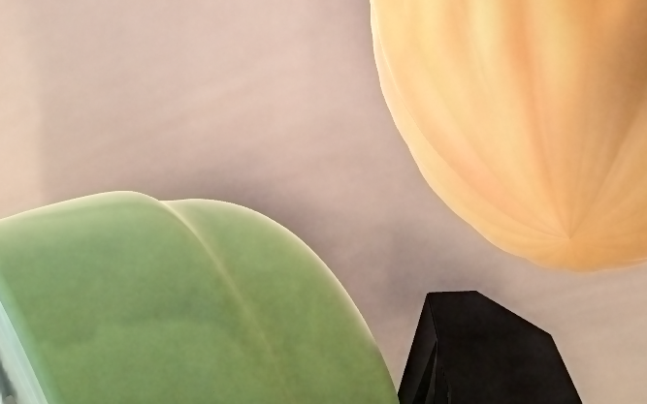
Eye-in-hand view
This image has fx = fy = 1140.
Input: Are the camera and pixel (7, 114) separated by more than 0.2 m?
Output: No.
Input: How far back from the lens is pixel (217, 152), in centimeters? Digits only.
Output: 11.9
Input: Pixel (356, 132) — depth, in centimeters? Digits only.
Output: 11.2
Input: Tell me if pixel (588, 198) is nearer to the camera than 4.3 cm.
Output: No.
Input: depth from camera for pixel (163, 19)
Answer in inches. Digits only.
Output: 4.2
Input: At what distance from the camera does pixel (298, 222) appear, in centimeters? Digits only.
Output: 12.4
